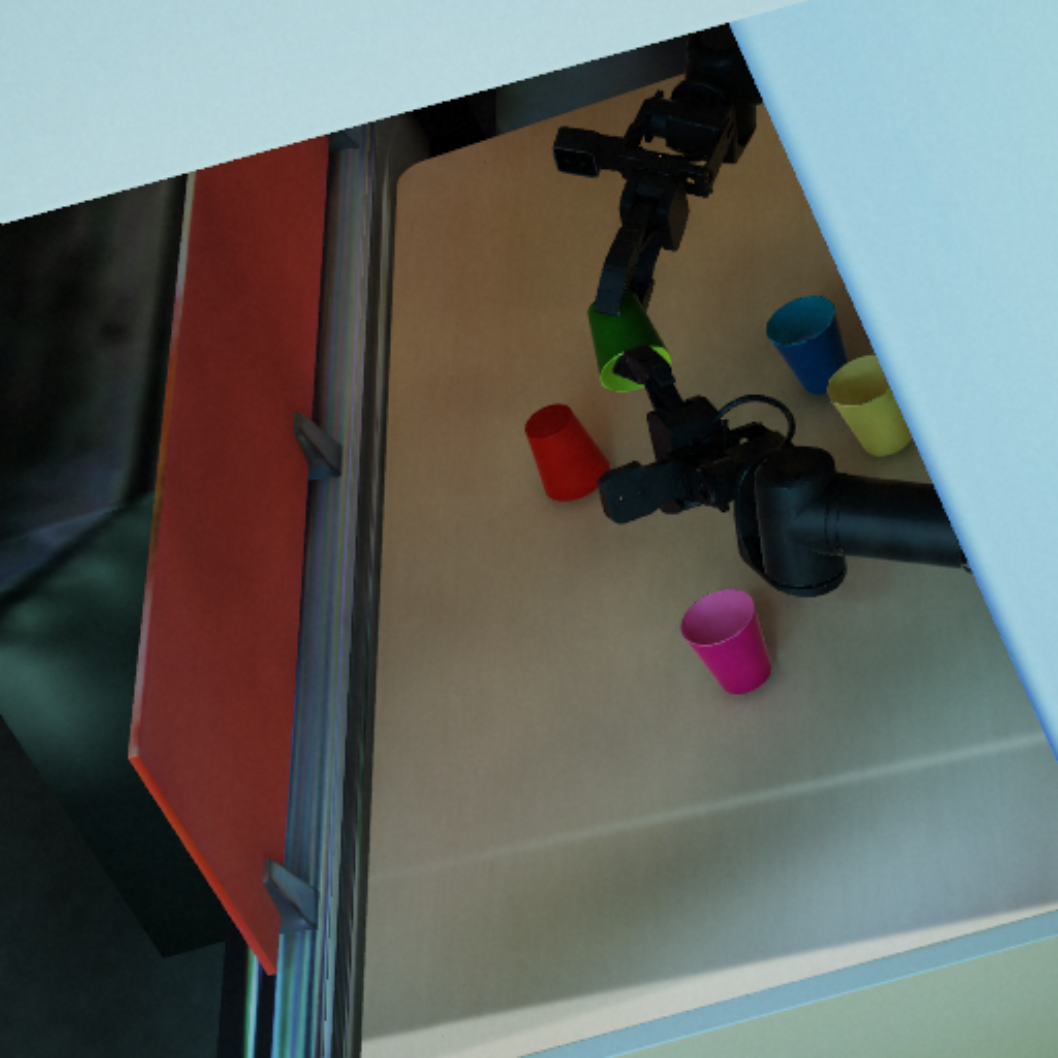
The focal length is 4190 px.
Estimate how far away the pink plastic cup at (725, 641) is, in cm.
411.2
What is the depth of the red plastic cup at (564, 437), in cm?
449.6
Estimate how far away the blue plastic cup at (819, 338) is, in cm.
438.6
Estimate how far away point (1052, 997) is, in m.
3.694
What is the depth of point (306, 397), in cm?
461.5
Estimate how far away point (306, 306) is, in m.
4.718
